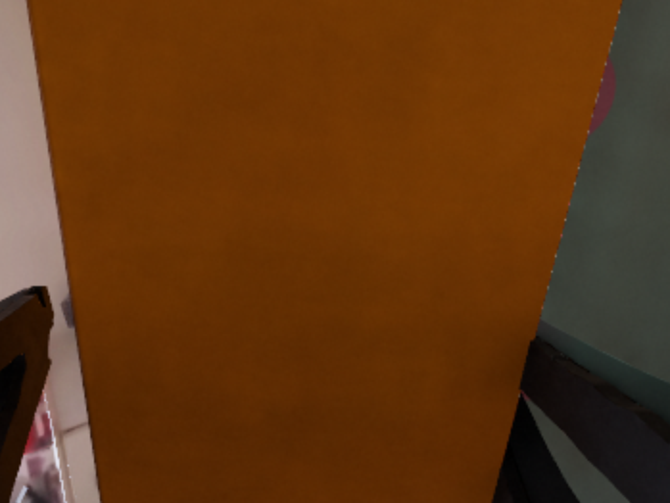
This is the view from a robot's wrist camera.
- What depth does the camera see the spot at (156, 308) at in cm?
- 6.2 cm
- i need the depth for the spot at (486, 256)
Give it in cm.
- 7.1 cm
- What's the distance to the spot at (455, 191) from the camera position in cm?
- 6.5 cm
